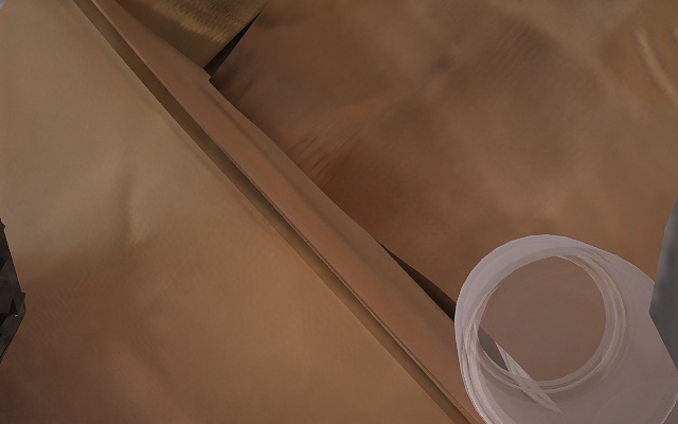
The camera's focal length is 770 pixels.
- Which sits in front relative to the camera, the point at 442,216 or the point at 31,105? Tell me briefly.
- Closer: the point at 31,105
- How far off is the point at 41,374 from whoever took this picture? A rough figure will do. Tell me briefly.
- Estimated at 0.22 m.
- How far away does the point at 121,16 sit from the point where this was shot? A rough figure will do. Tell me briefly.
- About 0.24 m from the camera.
